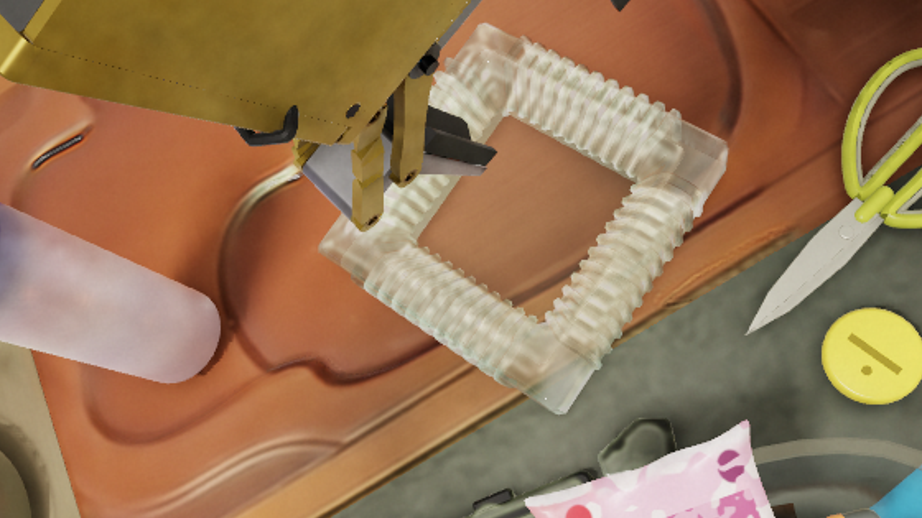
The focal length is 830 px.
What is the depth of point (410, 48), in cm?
18.0
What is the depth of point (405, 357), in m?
0.475
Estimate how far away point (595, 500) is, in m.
0.329
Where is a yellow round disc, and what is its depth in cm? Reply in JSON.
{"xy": [888, 356], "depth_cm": 40.1}
